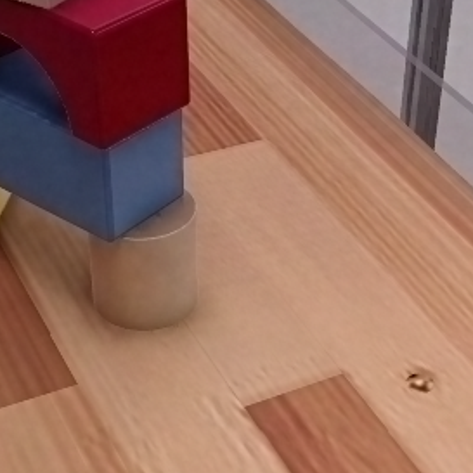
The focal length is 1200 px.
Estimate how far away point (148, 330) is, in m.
0.310
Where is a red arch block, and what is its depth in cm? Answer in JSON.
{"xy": [111, 87], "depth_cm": 26.1}
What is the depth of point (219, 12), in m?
0.456
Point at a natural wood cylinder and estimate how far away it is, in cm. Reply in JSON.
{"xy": [134, 272], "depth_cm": 29.8}
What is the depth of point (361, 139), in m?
0.392
